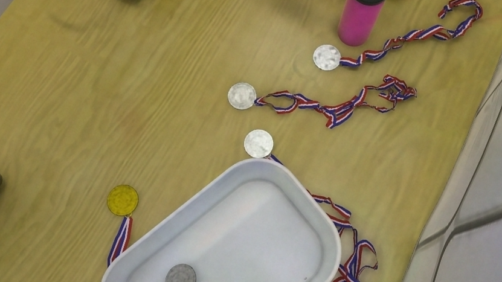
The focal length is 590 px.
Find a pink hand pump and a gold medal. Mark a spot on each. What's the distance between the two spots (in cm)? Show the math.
Pink hand pump: pixel (356, 27), depth ~ 71.1 cm
Gold medal: pixel (118, 201), depth ~ 69.2 cm
Gap in the image plane ~ 35.1 cm
Depth gap = 71.1 - 69.2 = 1.9 cm
Total distance = sqrt(gap in the image plane**2 + depth gap**2) = sqrt(35.1**2 + 1.9**2) = 35.2 cm
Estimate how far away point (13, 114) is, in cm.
72.5
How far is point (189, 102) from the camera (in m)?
0.736
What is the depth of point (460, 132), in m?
0.735
